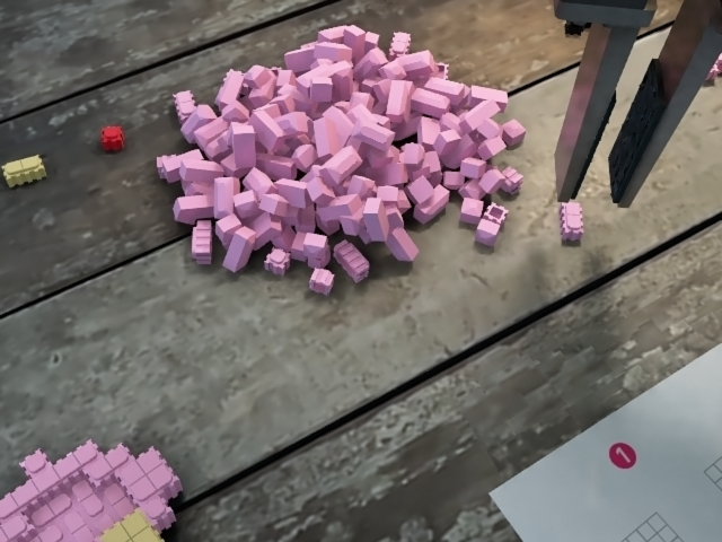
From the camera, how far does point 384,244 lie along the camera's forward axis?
0.357 metres

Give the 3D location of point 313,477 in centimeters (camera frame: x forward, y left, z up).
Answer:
(30.4, 1.6, -6.9)

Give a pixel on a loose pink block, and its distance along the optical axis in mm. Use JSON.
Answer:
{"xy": [569, 209], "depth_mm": 362}

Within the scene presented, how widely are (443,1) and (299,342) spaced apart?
0.646ft

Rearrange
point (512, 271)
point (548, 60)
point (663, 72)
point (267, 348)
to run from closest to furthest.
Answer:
point (663, 72), point (267, 348), point (512, 271), point (548, 60)

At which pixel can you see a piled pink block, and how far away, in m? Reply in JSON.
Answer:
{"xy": [468, 171], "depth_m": 0.362}

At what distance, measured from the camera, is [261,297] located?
1.119 feet

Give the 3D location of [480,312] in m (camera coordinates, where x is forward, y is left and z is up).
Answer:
(0.343, -0.045, -0.016)

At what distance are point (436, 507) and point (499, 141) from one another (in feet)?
0.481

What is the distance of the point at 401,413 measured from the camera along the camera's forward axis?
12.54 inches

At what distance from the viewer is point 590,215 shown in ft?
1.216

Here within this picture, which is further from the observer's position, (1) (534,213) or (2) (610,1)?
(1) (534,213)

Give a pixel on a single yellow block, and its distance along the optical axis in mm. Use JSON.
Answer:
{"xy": [25, 173], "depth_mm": 359}

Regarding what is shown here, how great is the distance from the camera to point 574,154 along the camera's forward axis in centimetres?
30.9

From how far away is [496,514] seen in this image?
301 millimetres

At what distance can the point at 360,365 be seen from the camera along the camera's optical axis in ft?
1.076

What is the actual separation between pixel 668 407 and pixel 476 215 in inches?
4.00

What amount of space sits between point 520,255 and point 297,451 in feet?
0.389

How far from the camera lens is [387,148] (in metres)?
0.347

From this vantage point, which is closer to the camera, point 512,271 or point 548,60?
point 512,271
